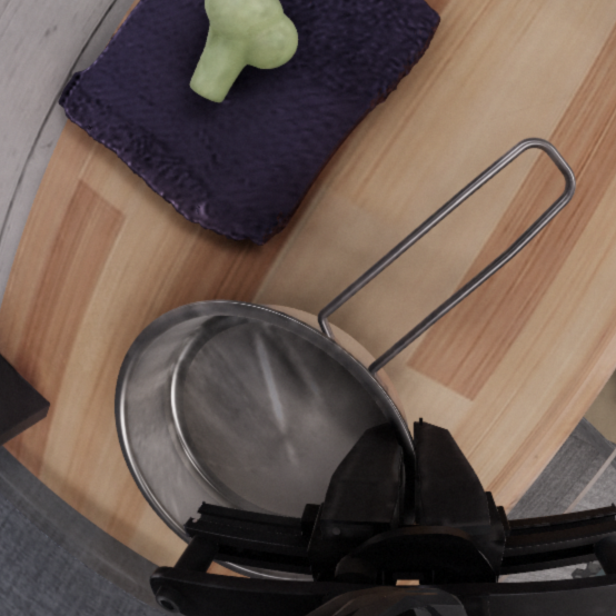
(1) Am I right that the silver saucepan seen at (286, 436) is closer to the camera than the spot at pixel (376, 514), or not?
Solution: Nope
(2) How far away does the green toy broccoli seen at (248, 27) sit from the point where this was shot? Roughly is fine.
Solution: 11 cm
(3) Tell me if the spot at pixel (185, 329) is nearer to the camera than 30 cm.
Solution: Yep
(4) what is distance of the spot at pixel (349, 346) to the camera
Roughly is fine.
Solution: 12 cm
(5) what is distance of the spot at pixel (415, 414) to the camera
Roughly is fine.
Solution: 16 cm
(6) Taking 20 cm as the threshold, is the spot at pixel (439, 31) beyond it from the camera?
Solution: Nope
